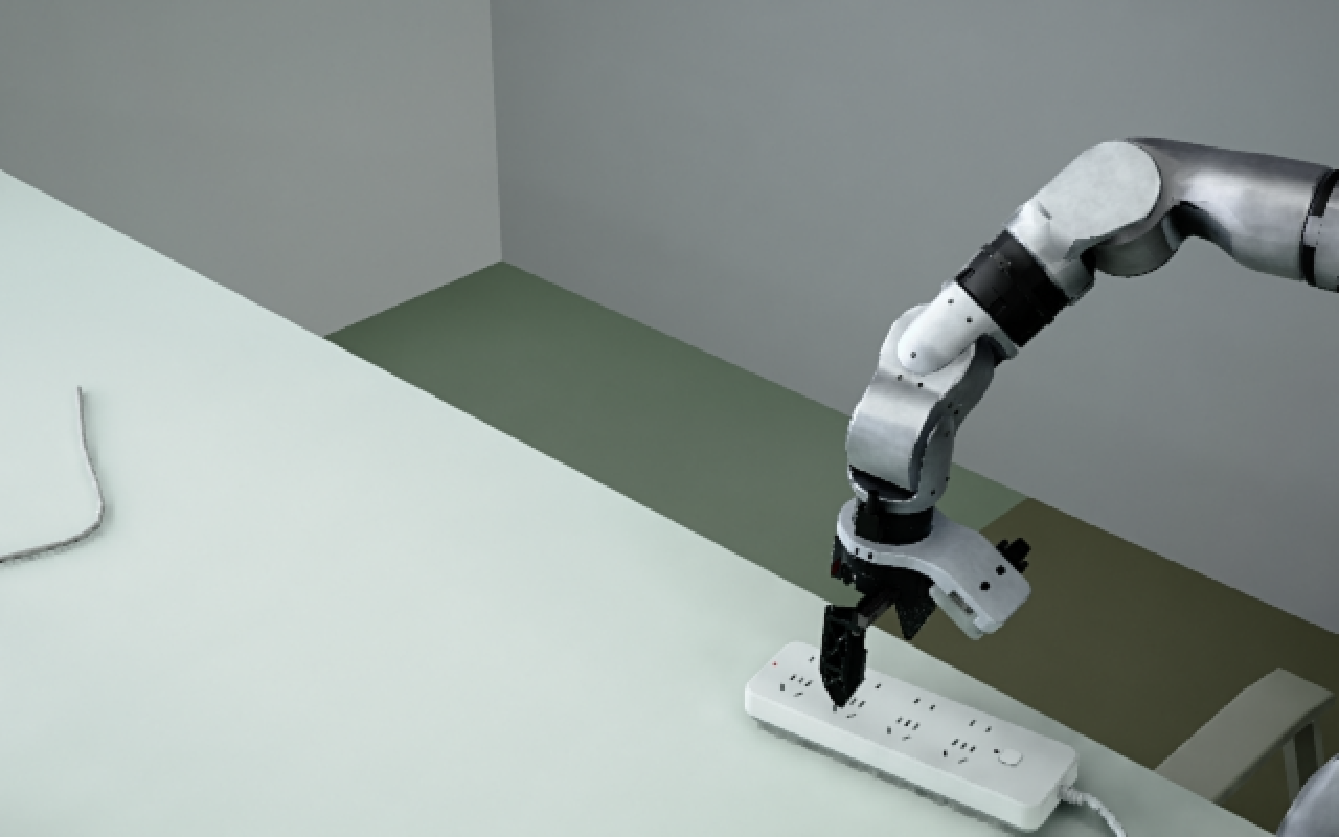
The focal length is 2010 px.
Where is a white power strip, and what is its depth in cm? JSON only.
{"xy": [921, 725], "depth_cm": 128.5}
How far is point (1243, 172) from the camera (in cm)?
113.0
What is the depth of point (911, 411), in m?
1.169
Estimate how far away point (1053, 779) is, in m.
1.240
